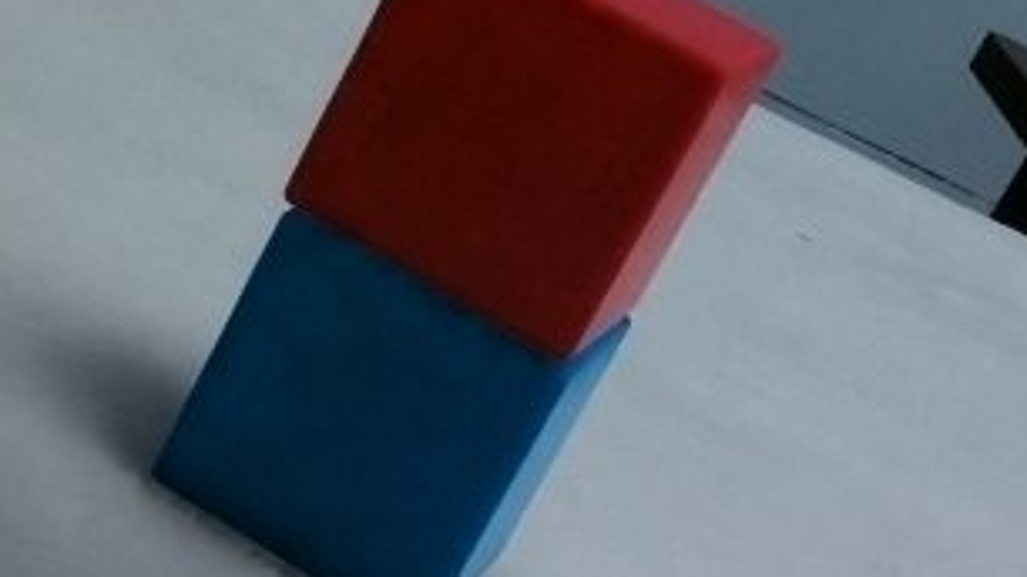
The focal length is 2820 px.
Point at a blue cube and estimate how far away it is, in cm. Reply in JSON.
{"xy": [364, 414], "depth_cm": 42.5}
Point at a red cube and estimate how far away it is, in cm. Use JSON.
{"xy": [612, 102], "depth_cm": 40.2}
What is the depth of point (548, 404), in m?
0.414
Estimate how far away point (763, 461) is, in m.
0.598
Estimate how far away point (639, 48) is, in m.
0.400
